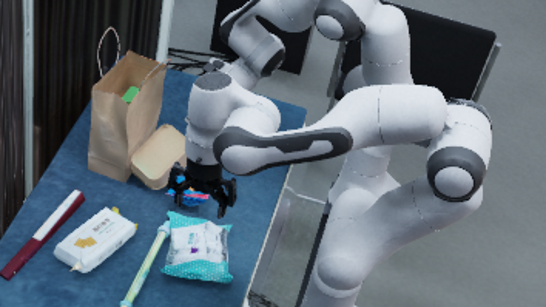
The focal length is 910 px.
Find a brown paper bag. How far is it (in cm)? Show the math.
Position in the image: (113, 150)
Edge pixels: (109, 177), (136, 53)
Size in the image = sqrt((136 - 109)^2 + (177 - 53)^2) = 127 px
Actual size: about 33.1 cm
Distance = focal length * actual size / size in the image = 910 * 33.1 / 127 = 237.2 cm
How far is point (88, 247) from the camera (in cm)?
216.0
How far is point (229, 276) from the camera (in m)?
2.19
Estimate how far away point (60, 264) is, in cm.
217.1
